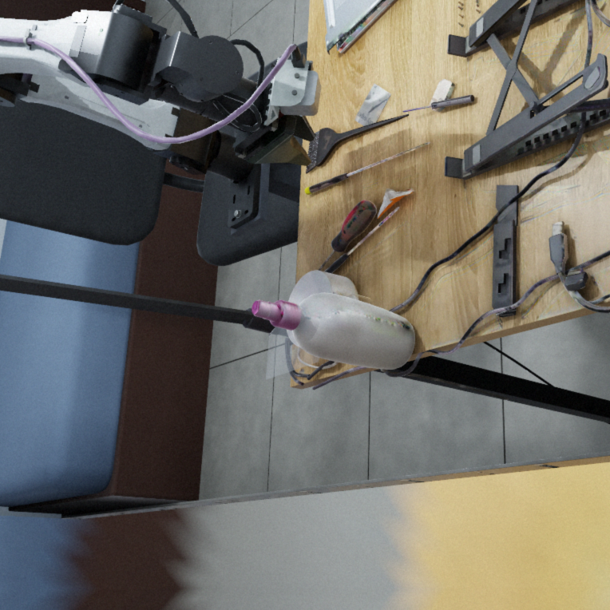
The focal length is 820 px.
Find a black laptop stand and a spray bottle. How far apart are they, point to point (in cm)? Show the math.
Black laptop stand: pixel (532, 129), depth ≈ 77.0 cm
Spray bottle: pixel (385, 334), depth ≈ 85.7 cm
Difference in the image plane ≈ 24.0 cm
Depth difference = 85.7 − 77.0 = 8.7 cm
Straight-line distance = √(difference in the image plane² + depth difference²) = √(24.0² + 8.7²) = 25.5 cm
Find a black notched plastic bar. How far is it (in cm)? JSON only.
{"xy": [503, 292], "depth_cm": 81.2}
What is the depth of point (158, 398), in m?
2.603
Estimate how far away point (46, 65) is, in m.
0.863
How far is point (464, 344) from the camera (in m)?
0.855
